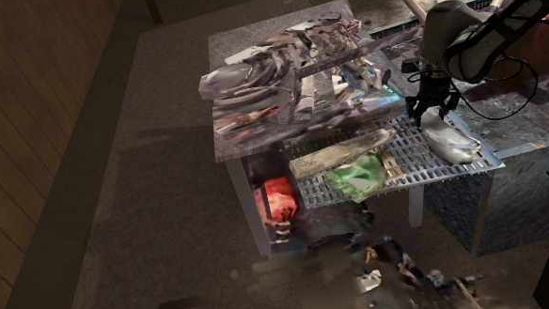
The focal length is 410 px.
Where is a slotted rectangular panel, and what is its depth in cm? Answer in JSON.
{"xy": [401, 164], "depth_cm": 114.4}
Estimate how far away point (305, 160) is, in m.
1.191
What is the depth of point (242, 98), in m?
1.581
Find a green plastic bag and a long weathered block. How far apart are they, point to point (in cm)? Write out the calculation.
Green plastic bag: at (365, 171), depth ≈ 112.3 cm
Long weathered block: at (329, 153), depth ≈ 119.2 cm
Difference across the image ≈ 9.5 cm
Depth difference = 119.2 − 112.3 = 6.9 cm
Total distance = √(difference across the image² + depth difference²) = √(9.5² + 6.9²) = 11.7 cm
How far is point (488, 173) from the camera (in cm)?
130.4
